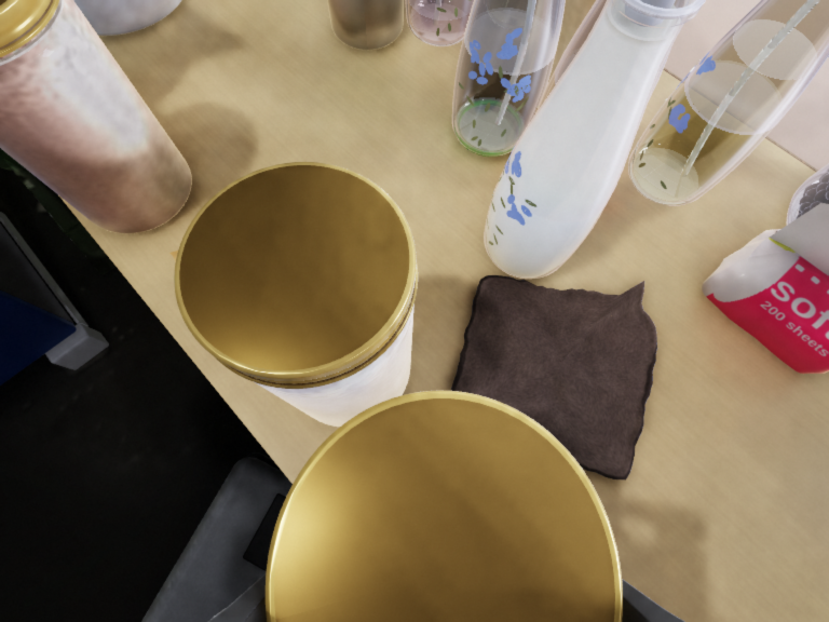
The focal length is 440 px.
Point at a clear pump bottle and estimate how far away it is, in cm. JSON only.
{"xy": [749, 85], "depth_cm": 26.6}
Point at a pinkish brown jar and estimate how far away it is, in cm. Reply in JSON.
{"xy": [140, 177], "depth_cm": 31.3}
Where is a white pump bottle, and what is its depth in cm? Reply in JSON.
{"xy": [548, 157], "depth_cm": 23.3}
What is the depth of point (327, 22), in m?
0.45
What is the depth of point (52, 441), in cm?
124.8
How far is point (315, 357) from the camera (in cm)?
14.9
